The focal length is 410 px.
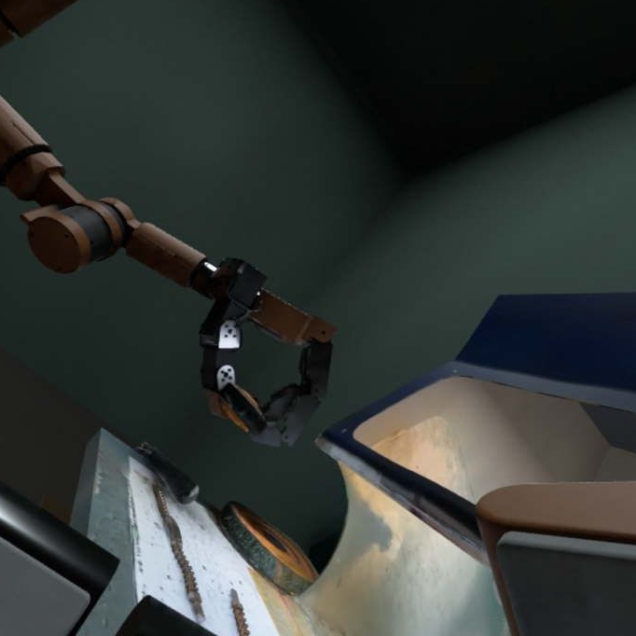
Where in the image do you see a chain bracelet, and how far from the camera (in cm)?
[234, 595], 31.6 cm

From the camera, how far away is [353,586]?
1.466ft

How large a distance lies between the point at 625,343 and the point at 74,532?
435mm

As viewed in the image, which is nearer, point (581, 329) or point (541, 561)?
point (541, 561)

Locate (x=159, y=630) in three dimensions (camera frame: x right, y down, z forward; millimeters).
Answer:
(-25, 50, 66)

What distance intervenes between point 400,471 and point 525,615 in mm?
269

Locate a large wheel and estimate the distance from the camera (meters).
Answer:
[279, 556], 0.442 meters

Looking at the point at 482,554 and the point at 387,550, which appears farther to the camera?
the point at 387,550

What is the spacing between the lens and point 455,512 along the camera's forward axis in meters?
0.261

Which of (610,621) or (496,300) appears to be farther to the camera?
(496,300)

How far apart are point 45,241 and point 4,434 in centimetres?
116.3

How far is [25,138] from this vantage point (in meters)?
0.447

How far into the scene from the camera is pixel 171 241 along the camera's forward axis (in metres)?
0.512

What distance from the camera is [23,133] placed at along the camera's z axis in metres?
0.448

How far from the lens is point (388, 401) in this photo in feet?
1.457

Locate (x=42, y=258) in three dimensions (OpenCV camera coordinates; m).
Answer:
(-0.308, -0.067, 0.453)

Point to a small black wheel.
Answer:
(249,420)

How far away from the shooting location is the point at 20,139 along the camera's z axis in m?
0.442

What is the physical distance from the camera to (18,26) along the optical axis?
19.79 inches

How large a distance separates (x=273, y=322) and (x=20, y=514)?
412 mm
